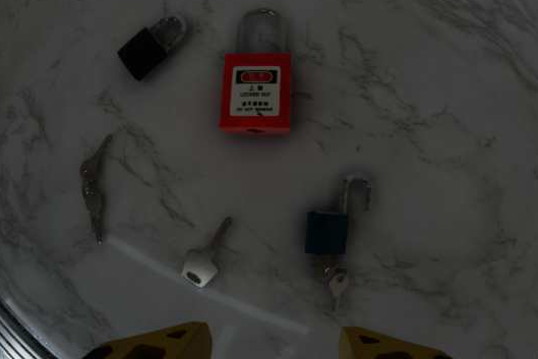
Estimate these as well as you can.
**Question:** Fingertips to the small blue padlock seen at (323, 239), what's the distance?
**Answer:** The fingertips are 70 millimetres from the small blue padlock seen at (323, 239).

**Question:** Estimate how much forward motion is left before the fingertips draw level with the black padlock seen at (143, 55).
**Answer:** Close to 100 millimetres.

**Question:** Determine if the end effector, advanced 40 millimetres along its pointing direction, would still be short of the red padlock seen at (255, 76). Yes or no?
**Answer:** yes

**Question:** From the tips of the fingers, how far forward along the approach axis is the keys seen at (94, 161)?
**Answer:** About 84 millimetres.

